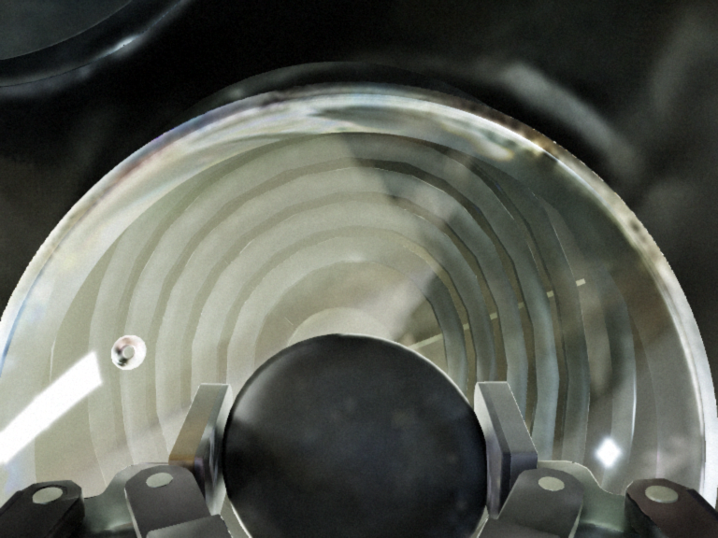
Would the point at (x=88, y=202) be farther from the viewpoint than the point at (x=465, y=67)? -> no
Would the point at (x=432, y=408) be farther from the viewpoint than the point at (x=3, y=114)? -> no
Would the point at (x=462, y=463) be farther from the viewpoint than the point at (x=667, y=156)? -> no
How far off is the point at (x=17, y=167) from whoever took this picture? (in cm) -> around 27 centimetres
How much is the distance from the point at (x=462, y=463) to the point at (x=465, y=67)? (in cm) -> around 15 centimetres
